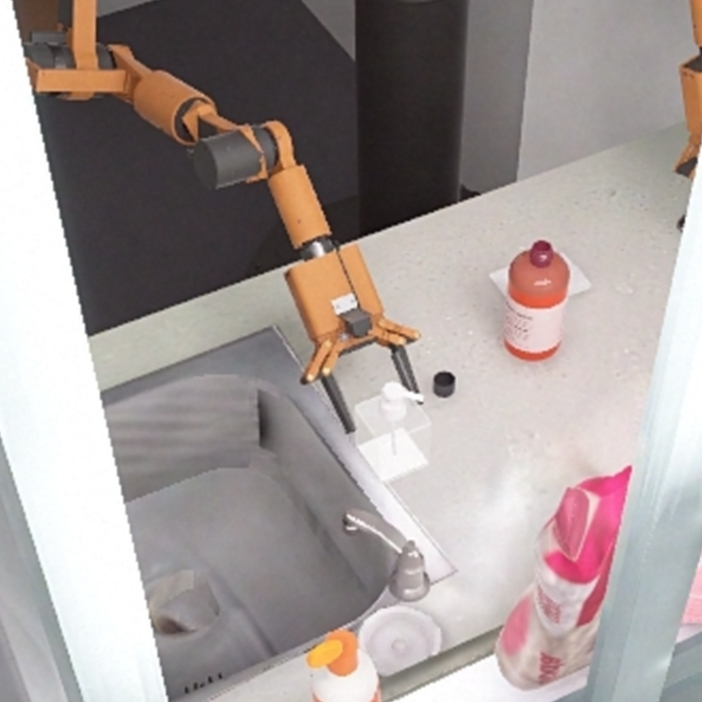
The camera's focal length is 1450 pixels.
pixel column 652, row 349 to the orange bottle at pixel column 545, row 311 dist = 0.16 m
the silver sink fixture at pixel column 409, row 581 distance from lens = 1.48 m
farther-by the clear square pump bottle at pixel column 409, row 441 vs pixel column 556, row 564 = 0.37 m
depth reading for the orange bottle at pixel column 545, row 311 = 1.66 m
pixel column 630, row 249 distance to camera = 1.85 m
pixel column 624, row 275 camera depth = 1.82 m
